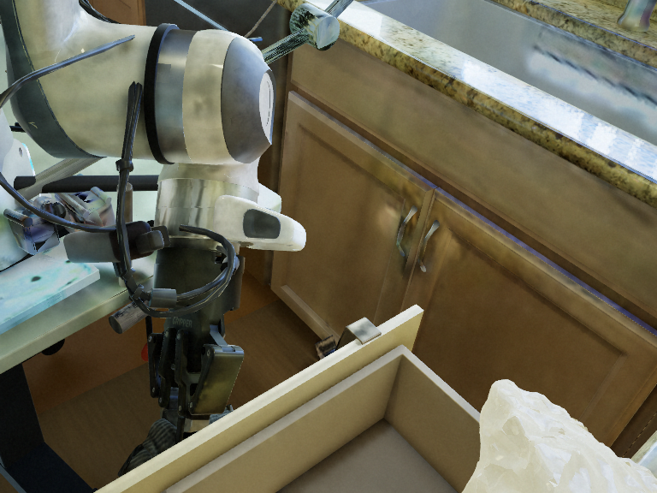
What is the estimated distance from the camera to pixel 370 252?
1.26 m

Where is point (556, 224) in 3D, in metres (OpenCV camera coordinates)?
(0.331, -0.032, 0.885)

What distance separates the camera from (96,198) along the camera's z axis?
2.076 feet

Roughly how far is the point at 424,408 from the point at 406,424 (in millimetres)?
41

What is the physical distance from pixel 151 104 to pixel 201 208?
10.6 cm

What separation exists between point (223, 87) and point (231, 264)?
0.389ft

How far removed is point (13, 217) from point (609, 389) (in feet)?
2.71

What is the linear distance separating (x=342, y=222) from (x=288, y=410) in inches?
32.16

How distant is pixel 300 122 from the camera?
1274 millimetres

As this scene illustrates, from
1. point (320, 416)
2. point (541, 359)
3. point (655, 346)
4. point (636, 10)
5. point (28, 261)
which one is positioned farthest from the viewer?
point (636, 10)

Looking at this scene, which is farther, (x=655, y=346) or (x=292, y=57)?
(x=292, y=57)

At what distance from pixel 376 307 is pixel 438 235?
0.946 ft

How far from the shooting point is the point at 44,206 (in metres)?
0.54

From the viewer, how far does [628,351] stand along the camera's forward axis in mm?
862

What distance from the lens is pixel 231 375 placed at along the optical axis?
0.47 meters

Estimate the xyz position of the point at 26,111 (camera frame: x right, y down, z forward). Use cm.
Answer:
(-20.4, -9.1, 41.2)

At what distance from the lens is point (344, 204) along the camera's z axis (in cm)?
127.1

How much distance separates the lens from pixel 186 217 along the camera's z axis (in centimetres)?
49.0

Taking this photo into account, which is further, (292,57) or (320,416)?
(292,57)

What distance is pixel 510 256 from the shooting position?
0.97 meters

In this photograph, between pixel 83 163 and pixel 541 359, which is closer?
pixel 83 163

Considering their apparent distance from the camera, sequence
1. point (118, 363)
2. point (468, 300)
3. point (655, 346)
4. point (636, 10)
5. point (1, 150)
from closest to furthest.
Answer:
point (1, 150) < point (655, 346) < point (468, 300) < point (636, 10) < point (118, 363)

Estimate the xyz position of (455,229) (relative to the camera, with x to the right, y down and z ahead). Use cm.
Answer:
(21.7, -2.8, 103.9)
